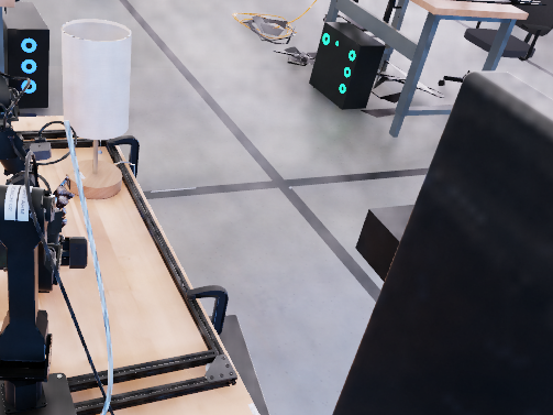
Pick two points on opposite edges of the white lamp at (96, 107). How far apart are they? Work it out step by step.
Physical size ≈ 43.8 cm
Edges: (96, 18), (96, 199)
Size in the image = 199 - 18 = 181 px
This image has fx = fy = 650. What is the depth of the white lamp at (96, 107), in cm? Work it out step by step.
Depth = focal length · physical size / size in the image = 650 · 43.8 / 181 = 157.3 cm
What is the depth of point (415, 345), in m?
0.440
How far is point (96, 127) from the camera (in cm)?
153.7
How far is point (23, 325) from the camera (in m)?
1.002
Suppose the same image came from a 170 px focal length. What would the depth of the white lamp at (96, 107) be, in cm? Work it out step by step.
Depth = focal length · physical size / size in the image = 170 · 43.8 / 181 = 41.1 cm
